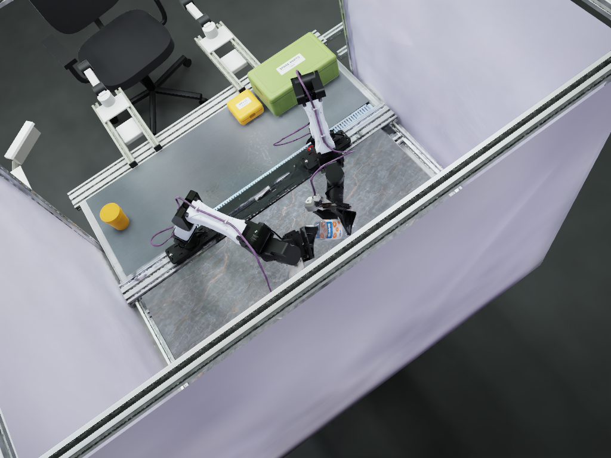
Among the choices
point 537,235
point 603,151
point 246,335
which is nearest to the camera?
point 246,335

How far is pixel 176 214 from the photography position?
155.0 cm

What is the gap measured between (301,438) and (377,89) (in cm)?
131.5

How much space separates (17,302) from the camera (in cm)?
117.8

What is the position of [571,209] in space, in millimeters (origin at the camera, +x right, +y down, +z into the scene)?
(1272, -96, 2594)

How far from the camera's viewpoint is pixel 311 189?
202.7 cm

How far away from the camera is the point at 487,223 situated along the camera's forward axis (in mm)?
1111

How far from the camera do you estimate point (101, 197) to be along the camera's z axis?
86.44 inches

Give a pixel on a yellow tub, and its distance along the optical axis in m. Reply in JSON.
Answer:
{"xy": [113, 212], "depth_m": 2.034}

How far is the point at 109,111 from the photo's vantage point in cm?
233.4

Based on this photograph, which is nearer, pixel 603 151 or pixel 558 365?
pixel 558 365

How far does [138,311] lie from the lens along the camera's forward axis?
2.007 meters

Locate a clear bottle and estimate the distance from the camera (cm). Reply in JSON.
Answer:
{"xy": [332, 228], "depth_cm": 173.0}

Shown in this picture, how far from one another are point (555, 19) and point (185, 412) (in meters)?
1.016

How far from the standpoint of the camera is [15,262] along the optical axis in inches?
51.50

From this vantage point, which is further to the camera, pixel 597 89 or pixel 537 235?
pixel 537 235

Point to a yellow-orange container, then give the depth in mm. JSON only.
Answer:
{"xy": [243, 101], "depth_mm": 2205}

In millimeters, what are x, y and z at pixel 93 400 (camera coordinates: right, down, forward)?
(-470, 380, 1202)

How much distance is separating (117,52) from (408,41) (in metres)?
1.906

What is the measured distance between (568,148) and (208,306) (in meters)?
1.276
